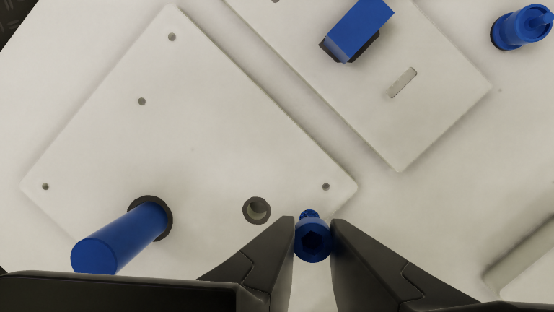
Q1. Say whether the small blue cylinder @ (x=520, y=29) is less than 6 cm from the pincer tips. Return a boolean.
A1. False

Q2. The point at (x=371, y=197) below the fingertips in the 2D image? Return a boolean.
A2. False

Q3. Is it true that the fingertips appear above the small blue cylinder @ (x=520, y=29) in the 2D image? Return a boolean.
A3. False

